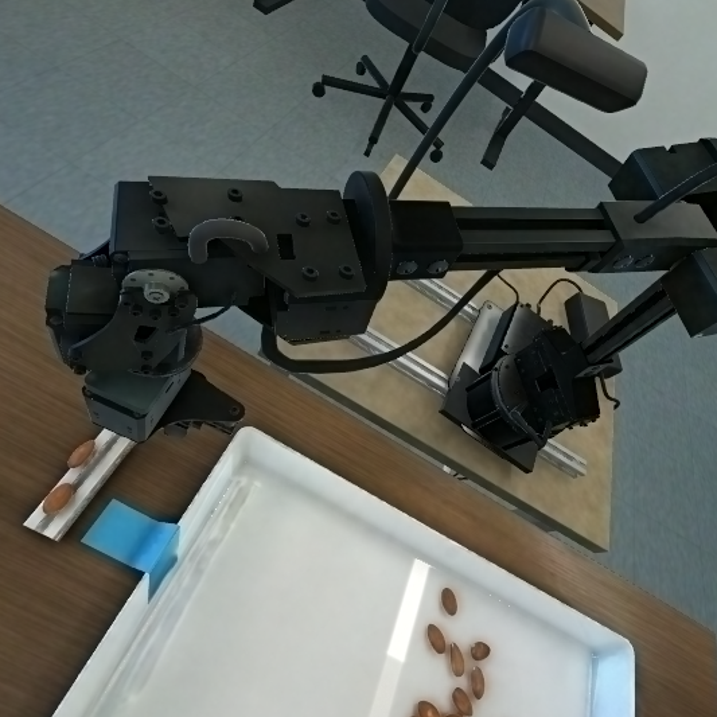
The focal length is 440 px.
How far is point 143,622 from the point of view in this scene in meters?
0.292

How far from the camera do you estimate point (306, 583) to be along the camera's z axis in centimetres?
33.7

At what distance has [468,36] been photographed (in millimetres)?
1592

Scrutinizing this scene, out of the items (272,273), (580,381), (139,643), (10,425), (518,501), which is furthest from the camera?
(518,501)

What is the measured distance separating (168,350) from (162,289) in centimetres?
4.1

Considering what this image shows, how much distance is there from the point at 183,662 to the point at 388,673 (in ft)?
0.471

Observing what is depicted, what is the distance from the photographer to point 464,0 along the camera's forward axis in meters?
1.357

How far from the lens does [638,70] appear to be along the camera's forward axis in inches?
9.40

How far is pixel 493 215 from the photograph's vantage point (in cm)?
18.2

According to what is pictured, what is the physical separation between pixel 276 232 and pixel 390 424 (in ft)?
1.315

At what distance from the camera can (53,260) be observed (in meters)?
0.374

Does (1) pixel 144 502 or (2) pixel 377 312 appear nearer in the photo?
(1) pixel 144 502

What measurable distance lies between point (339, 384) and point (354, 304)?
374 millimetres

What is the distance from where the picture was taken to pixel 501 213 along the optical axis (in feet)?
0.601

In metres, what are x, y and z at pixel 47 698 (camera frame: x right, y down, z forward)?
(-0.177, 0.193, 0.266)

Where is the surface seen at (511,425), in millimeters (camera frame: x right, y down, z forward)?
(165, 71, 468)

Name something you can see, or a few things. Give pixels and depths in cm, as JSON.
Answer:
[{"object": "white tray", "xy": [339, 619], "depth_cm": 33.5}, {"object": "white aluminium profile bar", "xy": [106, 462], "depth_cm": 30.6}]

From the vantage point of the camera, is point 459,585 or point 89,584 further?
point 459,585
